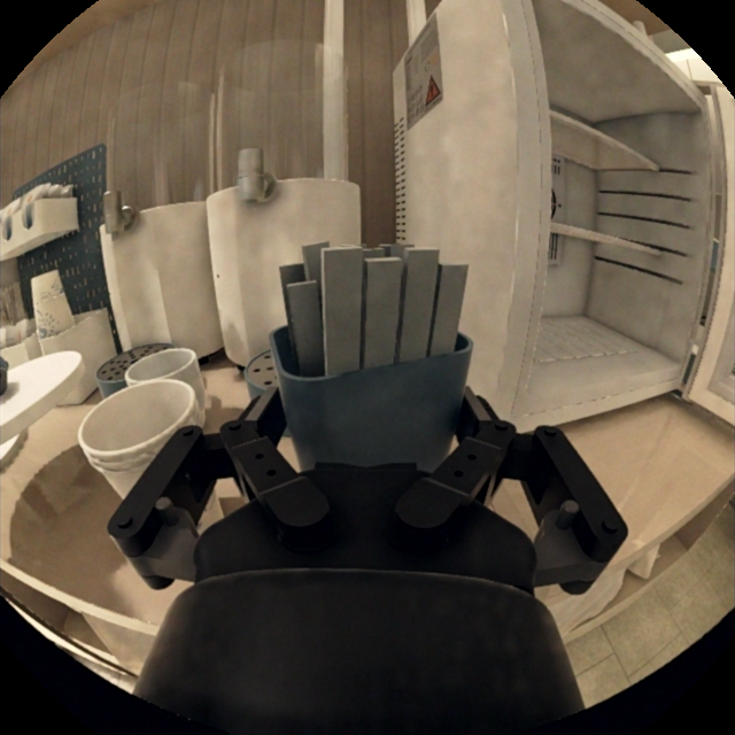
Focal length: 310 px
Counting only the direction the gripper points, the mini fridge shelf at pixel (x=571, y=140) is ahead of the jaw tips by 207 mm.
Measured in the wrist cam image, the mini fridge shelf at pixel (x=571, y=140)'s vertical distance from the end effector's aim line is 248 mm up.
